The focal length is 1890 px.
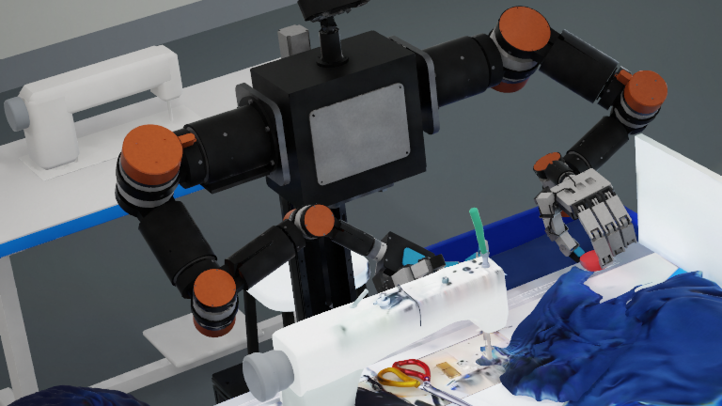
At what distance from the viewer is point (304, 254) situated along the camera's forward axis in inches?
172.91

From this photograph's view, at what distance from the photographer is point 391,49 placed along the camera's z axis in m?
4.02

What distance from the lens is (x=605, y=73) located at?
409.8cm

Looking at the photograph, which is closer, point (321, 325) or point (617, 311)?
point (321, 325)

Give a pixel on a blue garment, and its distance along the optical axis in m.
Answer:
[582, 339], 3.773 m

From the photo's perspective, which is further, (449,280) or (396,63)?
(396,63)

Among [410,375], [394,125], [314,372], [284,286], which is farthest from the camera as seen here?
[284,286]

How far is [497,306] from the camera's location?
12.080ft

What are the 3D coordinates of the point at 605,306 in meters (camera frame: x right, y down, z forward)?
(0.502, 0.213, 3.867)

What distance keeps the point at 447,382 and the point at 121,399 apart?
0.76 metres

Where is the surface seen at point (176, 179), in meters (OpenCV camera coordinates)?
(-0.377, -0.049, 3.856)

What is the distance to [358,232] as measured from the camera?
382.0 cm

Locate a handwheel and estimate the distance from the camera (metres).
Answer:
(256, 370), 3.475 metres

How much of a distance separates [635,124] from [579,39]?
0.729ft

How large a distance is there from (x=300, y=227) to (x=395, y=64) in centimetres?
42.5

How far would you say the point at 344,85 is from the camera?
3931mm

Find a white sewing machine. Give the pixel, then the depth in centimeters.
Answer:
(479,289), 364.2 centimeters

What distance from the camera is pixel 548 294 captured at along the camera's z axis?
3.95 metres

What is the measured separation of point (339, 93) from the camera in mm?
3932

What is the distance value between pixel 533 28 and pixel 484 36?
4.28 inches
